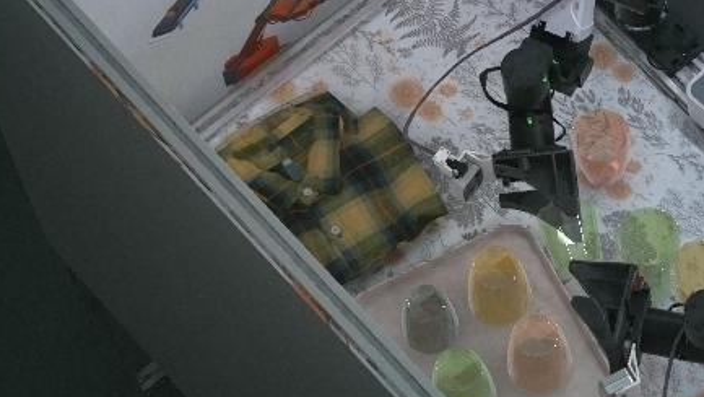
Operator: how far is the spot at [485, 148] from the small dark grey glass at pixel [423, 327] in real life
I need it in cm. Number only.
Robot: 31
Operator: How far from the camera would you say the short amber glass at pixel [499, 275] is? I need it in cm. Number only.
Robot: 465
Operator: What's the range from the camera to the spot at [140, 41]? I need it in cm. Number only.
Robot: 472
